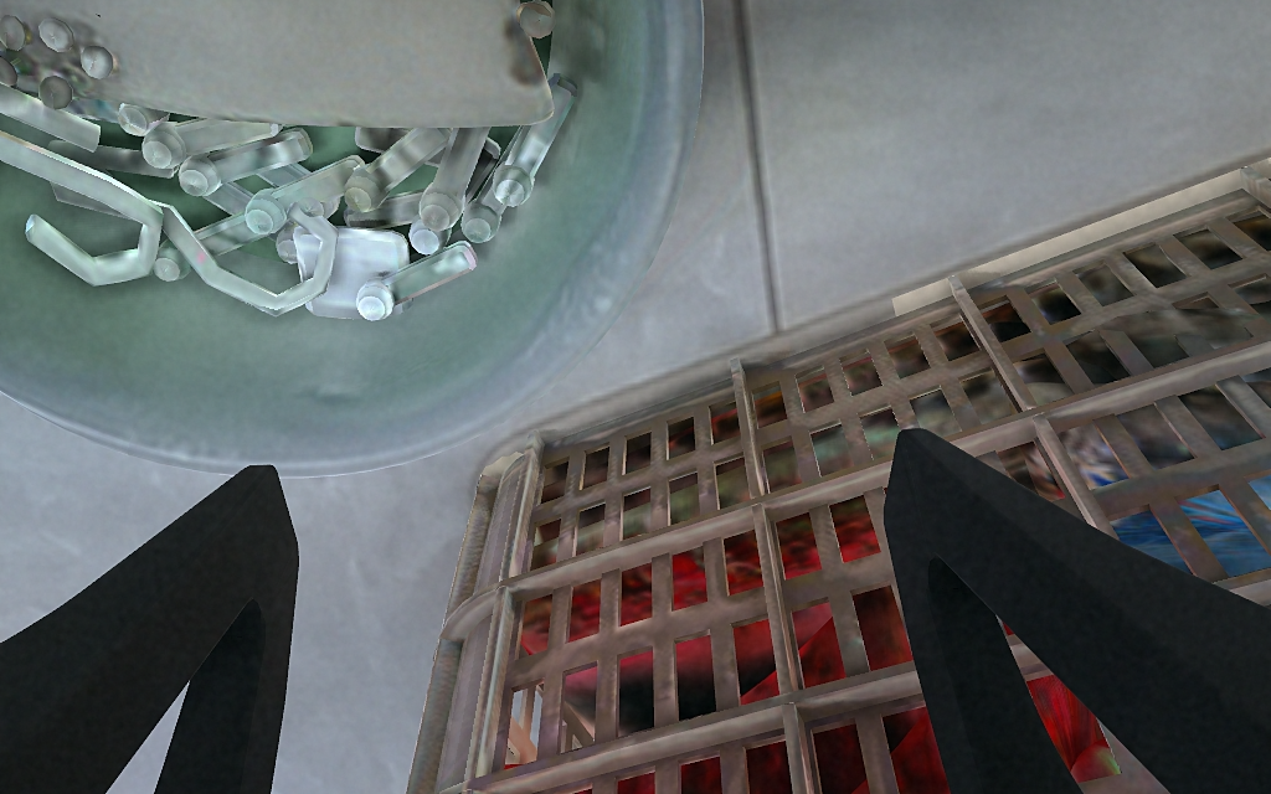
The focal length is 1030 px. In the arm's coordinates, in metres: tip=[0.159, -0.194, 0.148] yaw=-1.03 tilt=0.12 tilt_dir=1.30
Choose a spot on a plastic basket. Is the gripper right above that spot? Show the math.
Plastic basket: at (504, 537)
Going straight down, the gripper lands at: (621, 27)
Gap right in the picture ≈ -0.050 m
Gap up in the picture ≈ -0.198 m
Picture right, in the arm's axes = (cos(yaw), sin(yaw)) = (cos(-1.03), sin(-1.03)) = (0.515, -0.857)
Picture up, in the arm's axes = (-sin(yaw), cos(yaw)) = (0.857, 0.515)
Move = gap right × picture right + gap up × picture up = -0.050 × (0.515, -0.857) + (-0.198) × (0.857, 0.515) = (-0.195, -0.059) m
Target = tip + move = (0.159, -0.194) + (-0.195, -0.059) = (-0.036, -0.253) m
Length of the move = √((-0.195)² + (-0.059)²) = 0.204 m
Lined up (within 0.02 m)? 0.204 ≥ 0.02, so no
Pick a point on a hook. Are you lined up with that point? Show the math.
Hook: at (118, 262)
Going straight down, the gripper lands at: (621, 27)
Gap right in the picture ≈ -0.184 m
Gap up in the picture ≈ -0.085 m
Picture right, in the arm's axes = (cos(yaw), sin(yaw)) = (cos(-1.03), sin(-1.03)) = (0.515, -0.857)
Picture up, in the arm's axes = (-sin(yaw), cos(yaw)) = (0.857, 0.515)
Move = gap right × picture right + gap up × picture up = -0.184 × (0.515, -0.857) + (-0.085) × (0.857, 0.515) = (-0.168, 0.114) m
Target = tip + move = (0.159, -0.194) + (-0.168, 0.114) = (-0.009, -0.080) m
Length of the move = √((-0.168)² + 0.114²) = 0.203 m
Lined up (within 0.02 m)? 0.203 ≥ 0.02, so no
